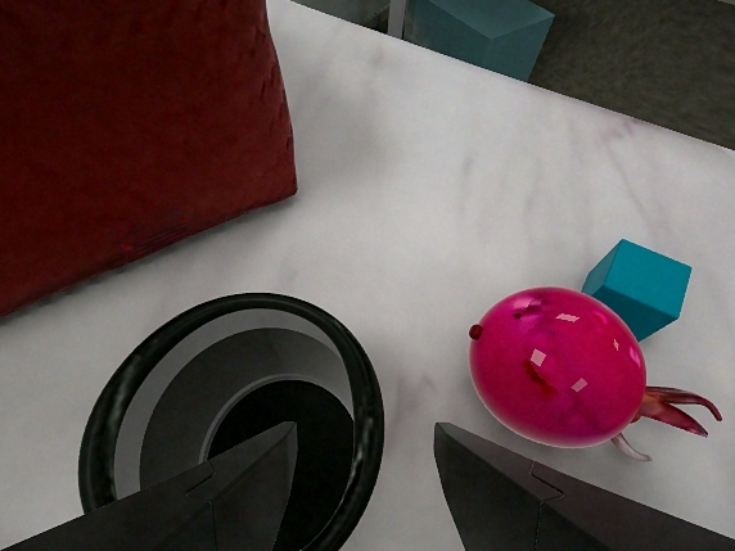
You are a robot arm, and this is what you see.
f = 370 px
Out of the spot at (334, 108) and the spot at (45, 491), which is closer in? Tell me briefly.
Answer: Looks like the spot at (45, 491).
How far away from the viewer does the spot at (192, 59) sit? Answer in a sentence.
Answer: It's about 17.0 centimeters away.
What is the true 3D distance from the spot at (334, 108) to the spot at (120, 410)? Tell me briefly.
Answer: About 32.5 centimeters, straight-line.
